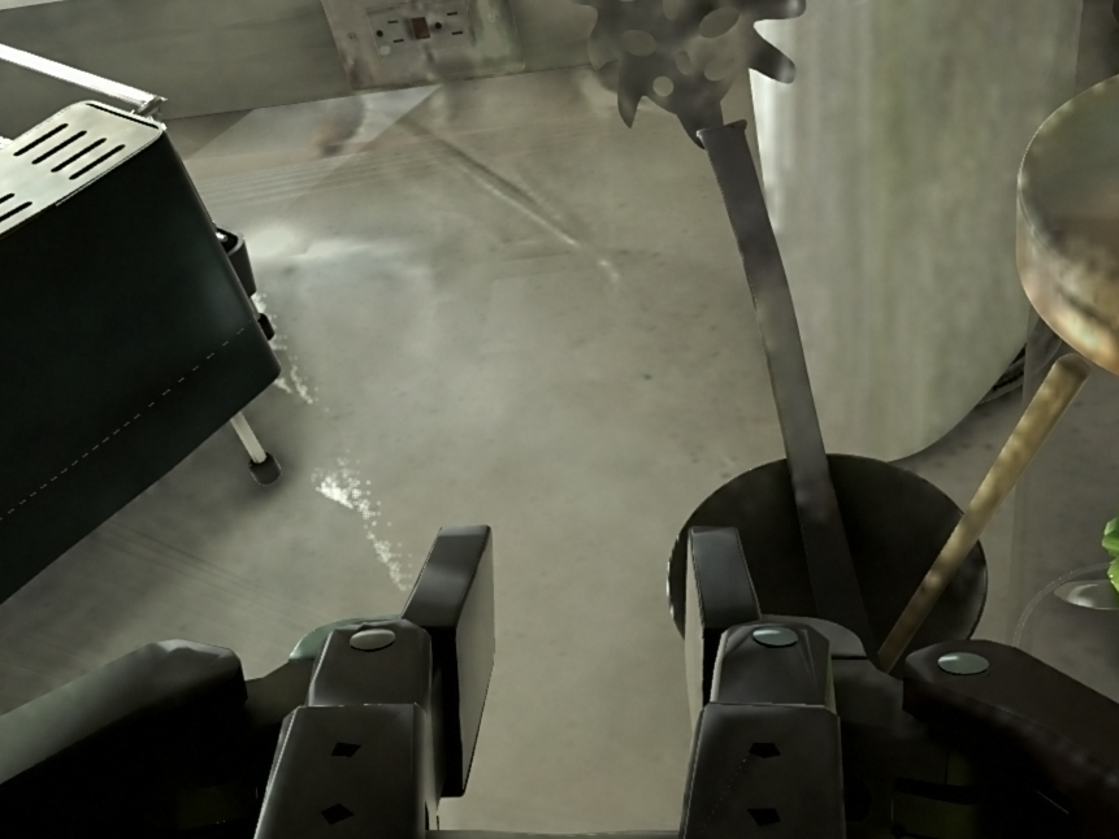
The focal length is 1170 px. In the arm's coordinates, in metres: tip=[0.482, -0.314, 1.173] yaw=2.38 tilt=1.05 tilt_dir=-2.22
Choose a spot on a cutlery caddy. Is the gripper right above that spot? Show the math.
Cutlery caddy: at (104, 369)
Where the gripper would land: below the picture
Gap right in the picture ≈ -0.238 m
Gap up in the picture ≈ 0.253 m
Picture right, in the arm's axes = (cos(yaw), sin(yaw)) = (cos(2.38), sin(2.38)) = (-0.724, 0.690)
Picture up, in the arm's axes = (-sin(yaw), cos(yaw)) = (-0.690, -0.724)
Move = gap right · picture right + gap up · picture up = -0.238 · (-0.724, 0.690) + 0.253 · (-0.690, -0.724) = (-0.002, -0.347) m
Target = tip + move = (0.482, -0.314) + (-0.002, -0.347) = (0.480, -0.661) m
Distance to move = √((-0.002)² + (-0.347)²) = 0.347 m
Lined up (within 0.02 m)? 0.347 ≥ 0.02, so no
